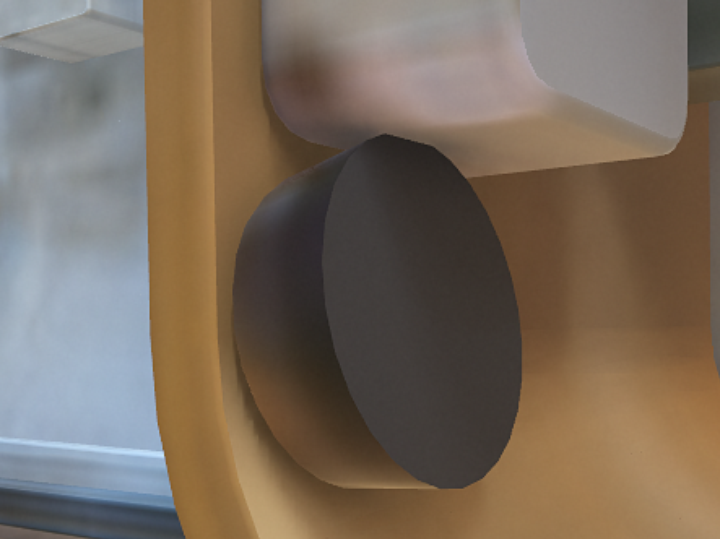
Relative to the camera, the dark short cylinder near x=369, y=270 sits at a depth of 15.8 cm.
The point at x=423, y=293 has a depth from the camera of 16.9 cm.
The point at x=602, y=10 lies at roughly 17.0 cm from the camera.
Along the camera's viewing axis, the point at x=600, y=153 is 19.2 cm out.
